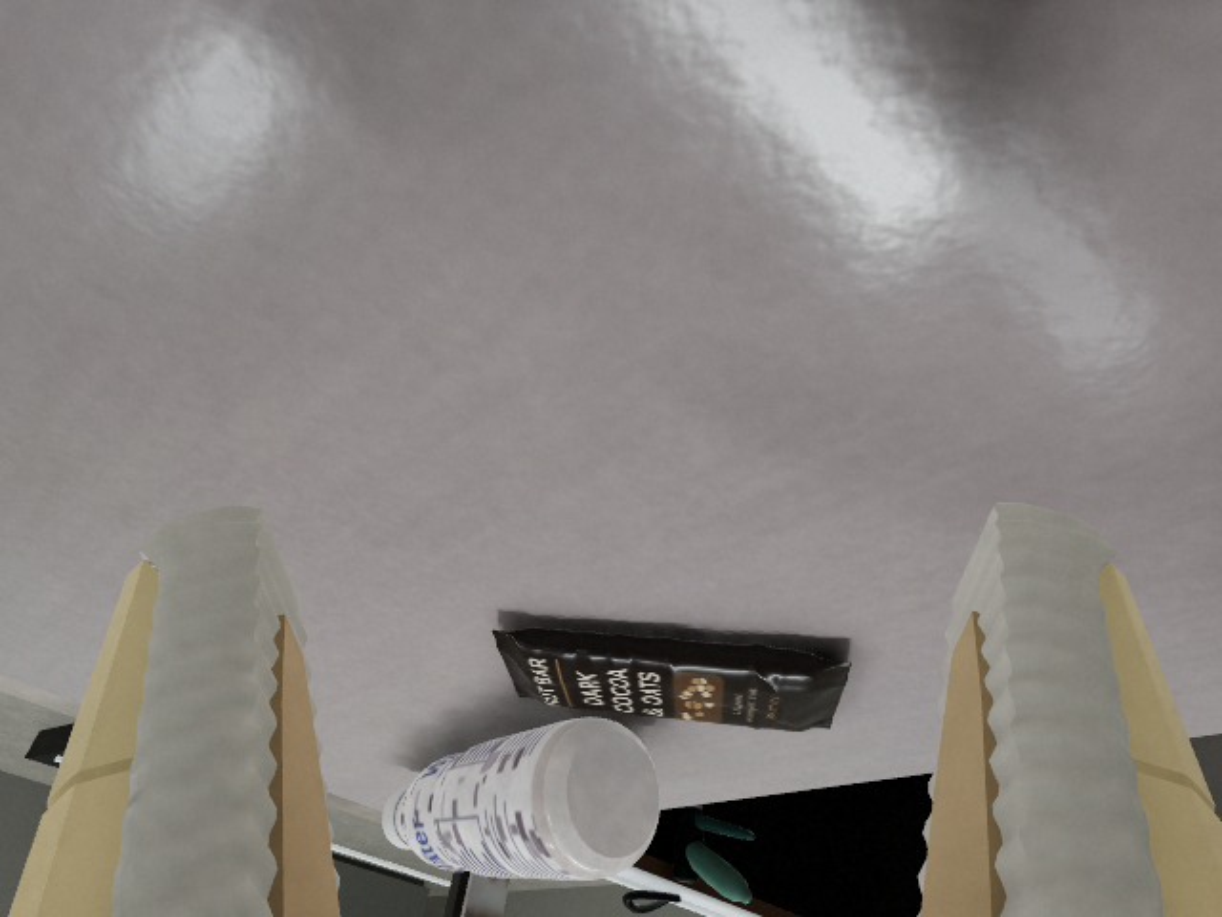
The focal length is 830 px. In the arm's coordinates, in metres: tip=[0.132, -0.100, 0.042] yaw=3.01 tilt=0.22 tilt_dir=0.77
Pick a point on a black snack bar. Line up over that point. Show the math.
Black snack bar: at (713, 673)
Going straight down, the gripper lands at: (664, 268)
Gap right in the picture ≈ 0.029 m
Gap up in the picture ≈ -0.172 m
Picture right, in the arm's axes = (cos(yaw), sin(yaw)) = (cos(3.01), sin(3.01)) = (-0.991, 0.131)
Picture up, in the arm's axes = (-sin(yaw), cos(yaw)) = (-0.131, -0.991)
Move = gap right · picture right + gap up · picture up = 0.029 · (-0.991, 0.131) + (-0.172) · (-0.131, -0.991) = (-0.006, 0.174) m
New position = tip + move = (0.132, -0.100) + (-0.006, 0.174) = (0.126, 0.074) m
Distance to move = √((-0.006)² + 0.174²) = 0.174 m
Lined up before moving (within 0.02 m)? 0.174 ≥ 0.02, so no
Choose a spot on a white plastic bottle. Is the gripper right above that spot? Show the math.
White plastic bottle: at (581, 776)
Going straight down, the gripper lands at: (664, 268)
Gap right in the picture ≈ -0.019 m
Gap up in the picture ≈ -0.241 m
Picture right, in the arm's axes = (cos(yaw), sin(yaw)) = (cos(3.01), sin(3.01)) = (-0.991, 0.131)
Picture up, in the arm's axes = (-sin(yaw), cos(yaw)) = (-0.131, -0.991)
Move = gap right · picture right + gap up · picture up = -0.019 · (-0.991, 0.131) + (-0.241) · (-0.131, -0.991) = (0.050, 0.236) m
New position = tip + move = (0.132, -0.100) + (0.050, 0.236) = (0.182, 0.136) m
Distance to move = √(0.050² + 0.236²) = 0.241 m
Lined up (within 0.02 m)? 0.241 ≥ 0.02, so no
